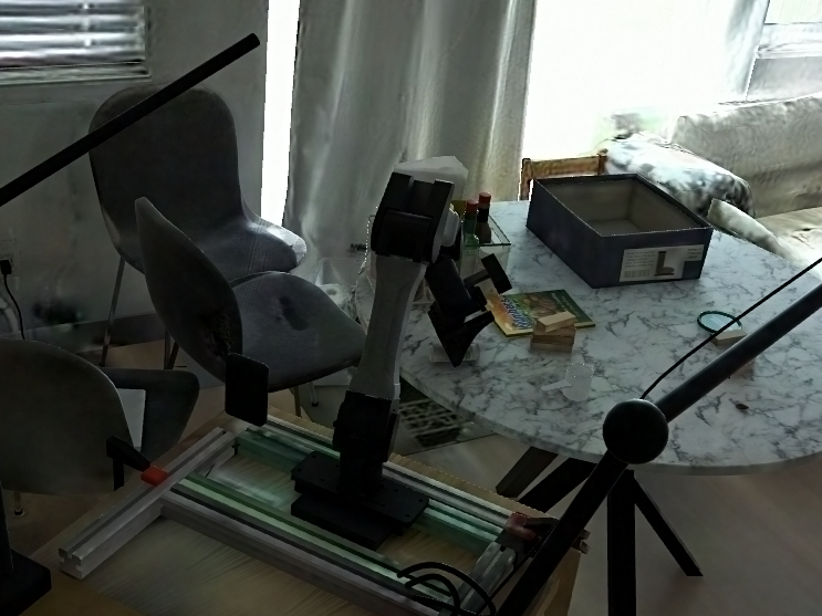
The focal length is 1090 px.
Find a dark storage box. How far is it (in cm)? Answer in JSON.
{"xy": [585, 219], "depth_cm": 251.1}
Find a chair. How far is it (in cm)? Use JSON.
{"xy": [269, 305], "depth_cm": 263.8}
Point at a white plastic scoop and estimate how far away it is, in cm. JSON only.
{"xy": [579, 384], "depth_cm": 183.3}
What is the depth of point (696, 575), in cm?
261.2
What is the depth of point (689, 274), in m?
2.300
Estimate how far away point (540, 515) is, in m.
1.623
